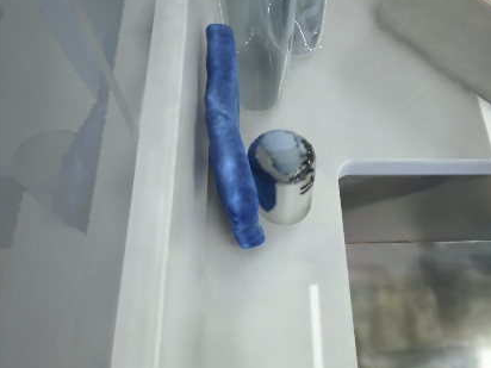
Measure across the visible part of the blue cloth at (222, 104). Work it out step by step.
Real size ≈ 12.7 cm
Endpoints: (210, 24), (244, 248)
Size in the image = √((244 - 210)² + (248 - 24)²) = 227 px
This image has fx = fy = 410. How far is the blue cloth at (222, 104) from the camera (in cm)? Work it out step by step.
Depth = focal length × real size / size in the image = 410 × 12.7 / 227 = 22.9 cm
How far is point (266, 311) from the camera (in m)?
0.242
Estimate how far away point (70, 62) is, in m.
0.104
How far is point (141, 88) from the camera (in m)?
0.169
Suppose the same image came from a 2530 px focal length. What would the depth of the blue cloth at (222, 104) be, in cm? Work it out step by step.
Depth = focal length × real size / size in the image = 2530 × 12.7 / 227 = 141.5 cm
